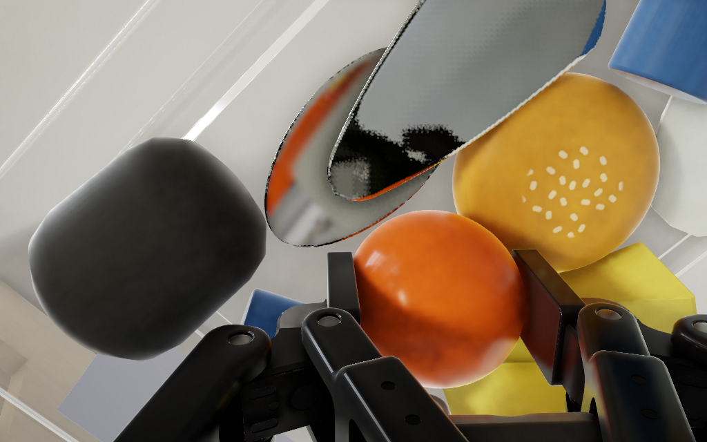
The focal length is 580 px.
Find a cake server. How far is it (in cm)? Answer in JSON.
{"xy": [447, 83], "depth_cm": 15.3}
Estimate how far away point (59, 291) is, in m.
0.14
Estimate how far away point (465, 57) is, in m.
0.15
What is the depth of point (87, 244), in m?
0.14
